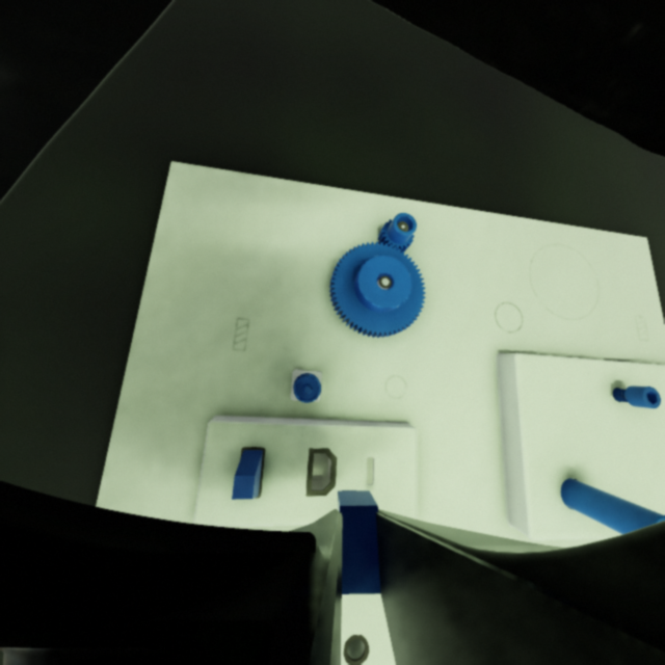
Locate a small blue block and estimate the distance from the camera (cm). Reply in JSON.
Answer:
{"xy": [251, 470], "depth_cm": 10.6}

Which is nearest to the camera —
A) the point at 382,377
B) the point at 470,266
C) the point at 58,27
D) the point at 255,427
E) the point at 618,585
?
the point at 618,585

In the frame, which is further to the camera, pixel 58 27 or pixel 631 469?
pixel 58 27

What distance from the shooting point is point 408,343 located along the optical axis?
151 millimetres

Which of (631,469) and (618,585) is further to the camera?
(631,469)

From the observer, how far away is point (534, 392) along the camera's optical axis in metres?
0.142

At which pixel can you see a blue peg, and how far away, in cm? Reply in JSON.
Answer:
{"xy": [624, 523], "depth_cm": 10.7}

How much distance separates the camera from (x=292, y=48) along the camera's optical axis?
0.188m

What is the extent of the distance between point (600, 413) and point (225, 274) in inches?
10.03

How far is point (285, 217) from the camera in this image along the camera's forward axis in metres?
0.154

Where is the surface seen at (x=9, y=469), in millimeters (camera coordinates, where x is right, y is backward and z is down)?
(-167, -118, 71)

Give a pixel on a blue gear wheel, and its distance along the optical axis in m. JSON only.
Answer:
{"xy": [398, 302], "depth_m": 0.133}

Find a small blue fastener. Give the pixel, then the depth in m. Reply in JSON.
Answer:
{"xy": [649, 401], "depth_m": 0.138}

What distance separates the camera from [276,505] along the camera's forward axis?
0.117 metres

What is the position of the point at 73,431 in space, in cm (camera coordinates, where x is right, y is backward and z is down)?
(-14.2, -12.4, 5.4)

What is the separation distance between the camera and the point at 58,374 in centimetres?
12.7

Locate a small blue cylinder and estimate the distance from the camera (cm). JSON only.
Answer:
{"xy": [307, 388], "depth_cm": 10.5}

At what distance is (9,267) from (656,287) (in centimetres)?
45.9

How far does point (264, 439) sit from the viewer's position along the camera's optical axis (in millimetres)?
122

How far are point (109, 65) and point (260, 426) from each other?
744 mm

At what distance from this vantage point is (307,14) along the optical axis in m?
0.193

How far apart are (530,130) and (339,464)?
0.318 metres
